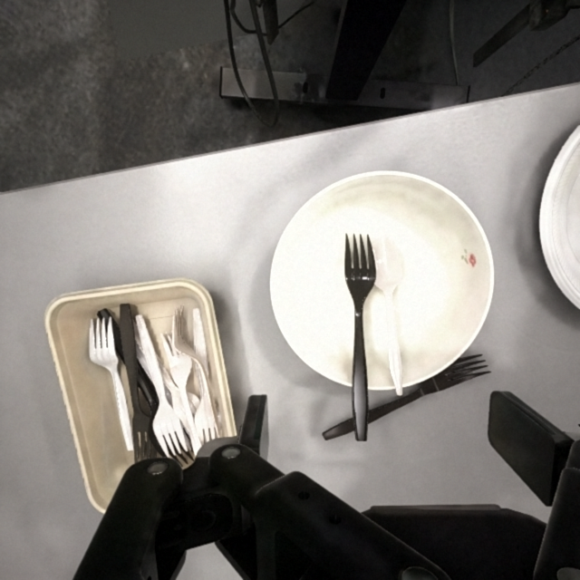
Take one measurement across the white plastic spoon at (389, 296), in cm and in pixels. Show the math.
Physical size ~ 14.1 cm
Endpoints: (385, 237), (396, 392)
Size in the image = sqrt((396 - 385)**2 + (392 - 237)**2) = 155 px
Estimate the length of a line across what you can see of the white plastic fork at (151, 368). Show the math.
Physical size ~ 14.4 cm
Endpoints: (137, 315), (174, 454)
Size in the image = sqrt((174 - 137)**2 + (454 - 315)**2) = 144 px
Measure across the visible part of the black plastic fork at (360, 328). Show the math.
Physical size ~ 17.8 cm
Endpoints: (360, 233), (360, 441)
Size in the image = 441 - 233 = 208 px
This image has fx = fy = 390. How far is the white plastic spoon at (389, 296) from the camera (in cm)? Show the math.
Depth = focal length * physical size / size in the image = 390 * 14.1 / 155 = 35.5 cm
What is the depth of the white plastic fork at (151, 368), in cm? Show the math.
Depth = focal length * physical size / size in the image = 390 * 14.4 / 144 = 39.0 cm
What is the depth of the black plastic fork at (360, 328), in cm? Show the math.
Depth = focal length * physical size / size in the image = 390 * 17.8 / 208 = 33.4 cm
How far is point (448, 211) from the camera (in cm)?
32.0
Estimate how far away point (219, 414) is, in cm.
38.9
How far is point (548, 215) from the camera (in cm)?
34.6
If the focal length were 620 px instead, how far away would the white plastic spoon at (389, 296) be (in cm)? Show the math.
Depth = focal length * physical size / size in the image = 620 * 14.1 / 155 = 56.4 cm
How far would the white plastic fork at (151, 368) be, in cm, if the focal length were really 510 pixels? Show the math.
Depth = focal length * physical size / size in the image = 510 * 14.4 / 144 = 51.0 cm
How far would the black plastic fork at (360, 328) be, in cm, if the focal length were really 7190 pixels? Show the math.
Depth = focal length * physical size / size in the image = 7190 * 17.8 / 208 = 615.3 cm
